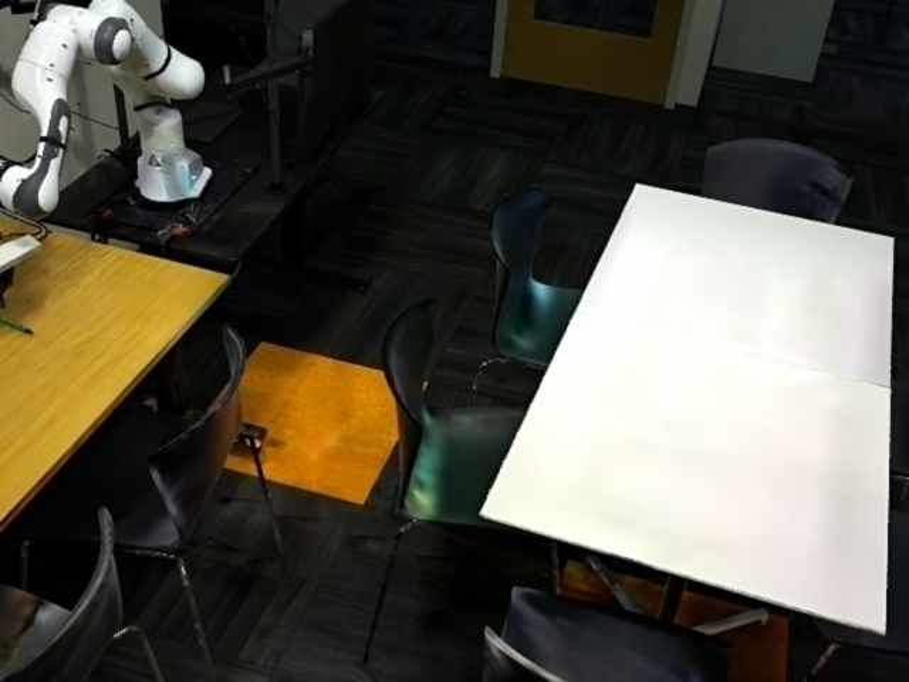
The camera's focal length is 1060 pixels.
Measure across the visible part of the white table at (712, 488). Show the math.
Physical size ~ 76.3 cm
Edge pixels: (514, 440), (887, 531)
Size in the image = sqrt((887 - 514)**2 + (531 - 440)**2) = 384 px
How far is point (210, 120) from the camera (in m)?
3.335
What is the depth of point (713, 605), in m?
2.860
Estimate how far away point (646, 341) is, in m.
2.561
